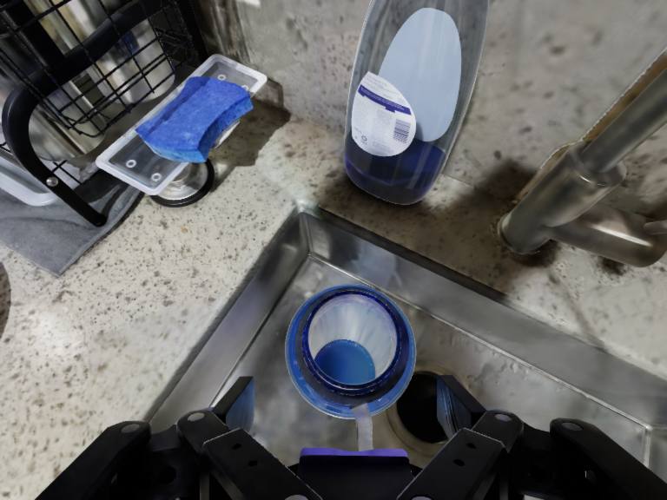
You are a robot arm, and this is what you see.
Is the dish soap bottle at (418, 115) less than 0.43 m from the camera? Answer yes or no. Yes.
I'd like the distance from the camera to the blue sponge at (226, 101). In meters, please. 0.323
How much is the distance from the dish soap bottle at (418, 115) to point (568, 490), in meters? 0.249
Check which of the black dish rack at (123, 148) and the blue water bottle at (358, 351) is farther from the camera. blue water bottle
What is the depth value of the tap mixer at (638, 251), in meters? 0.289
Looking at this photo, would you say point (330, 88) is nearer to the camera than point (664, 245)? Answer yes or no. No.
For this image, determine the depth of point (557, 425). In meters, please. 0.099
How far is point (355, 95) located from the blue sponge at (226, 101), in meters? 0.136
